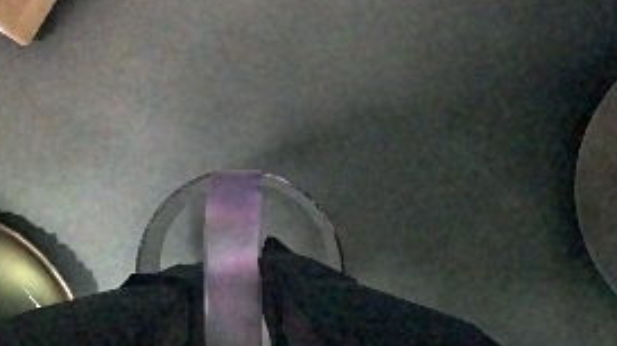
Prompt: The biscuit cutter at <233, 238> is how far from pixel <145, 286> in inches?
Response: Approx. 0.9 inches

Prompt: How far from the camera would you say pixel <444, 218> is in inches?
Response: Approx. 8.7 inches

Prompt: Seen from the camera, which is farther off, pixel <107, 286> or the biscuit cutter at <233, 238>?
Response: Pixel <107, 286>

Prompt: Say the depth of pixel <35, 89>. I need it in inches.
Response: Approx. 8.5 inches

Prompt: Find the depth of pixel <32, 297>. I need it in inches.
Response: Approx. 7.7 inches

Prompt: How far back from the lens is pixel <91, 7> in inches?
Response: Approx. 8.6 inches

